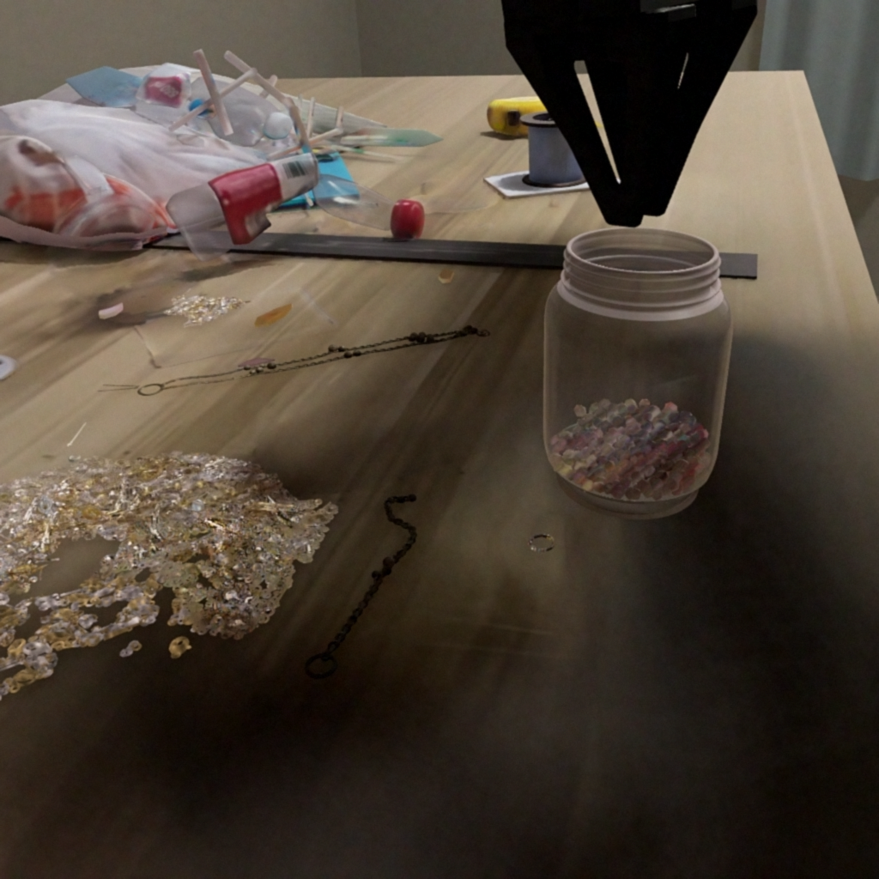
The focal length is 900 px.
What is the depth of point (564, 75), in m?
0.319
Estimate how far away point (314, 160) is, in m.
0.716
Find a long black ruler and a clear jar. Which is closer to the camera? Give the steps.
Long black ruler: at (297, 247), depth ≈ 75.9 cm
Clear jar: at (659, 359), depth ≈ 35.4 cm
Compare the depths: 35.4 < 75.9
Answer: clear jar
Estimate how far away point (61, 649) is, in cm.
34.7
